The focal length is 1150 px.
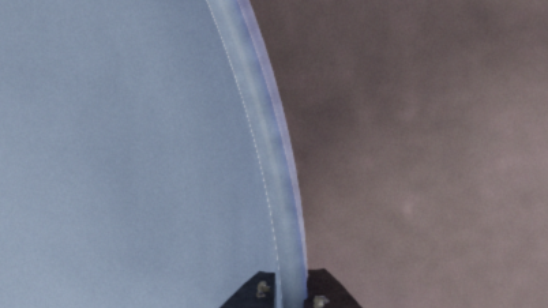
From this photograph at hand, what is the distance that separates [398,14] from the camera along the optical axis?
0.199 meters

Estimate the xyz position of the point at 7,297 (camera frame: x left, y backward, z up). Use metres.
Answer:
(0.043, -0.189, -0.023)

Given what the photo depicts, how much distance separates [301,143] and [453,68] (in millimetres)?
35

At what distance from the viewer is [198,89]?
0.503 feet

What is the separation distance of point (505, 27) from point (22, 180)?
8.2 centimetres

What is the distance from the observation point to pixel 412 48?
200 mm

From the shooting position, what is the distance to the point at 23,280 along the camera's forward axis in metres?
0.186

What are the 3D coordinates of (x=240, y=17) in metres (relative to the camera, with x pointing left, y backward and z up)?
(0.003, -0.115, 0.014)

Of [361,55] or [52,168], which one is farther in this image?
[361,55]

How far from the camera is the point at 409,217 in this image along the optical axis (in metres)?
0.213

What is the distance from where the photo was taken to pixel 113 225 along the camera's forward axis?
0.171 metres

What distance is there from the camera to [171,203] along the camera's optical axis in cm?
16.4

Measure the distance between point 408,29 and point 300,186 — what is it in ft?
0.131

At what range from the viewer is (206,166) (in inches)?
6.22

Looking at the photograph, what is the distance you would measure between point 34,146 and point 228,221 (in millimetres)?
34

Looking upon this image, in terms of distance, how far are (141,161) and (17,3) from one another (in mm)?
28

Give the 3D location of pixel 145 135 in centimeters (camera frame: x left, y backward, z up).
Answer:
(1.8, -16.1, 0.3)

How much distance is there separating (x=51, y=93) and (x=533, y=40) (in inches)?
3.12

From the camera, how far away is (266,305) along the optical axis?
0.407 feet
